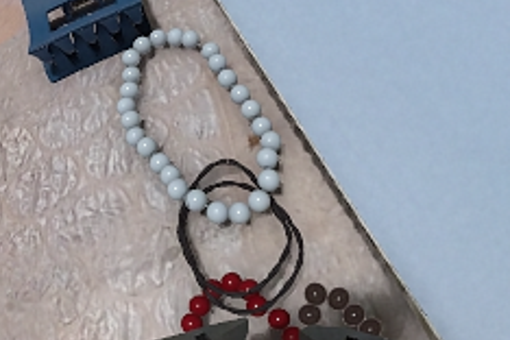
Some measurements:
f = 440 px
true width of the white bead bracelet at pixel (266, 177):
5.7 centimetres
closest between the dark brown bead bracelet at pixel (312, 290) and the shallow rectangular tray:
the dark brown bead bracelet
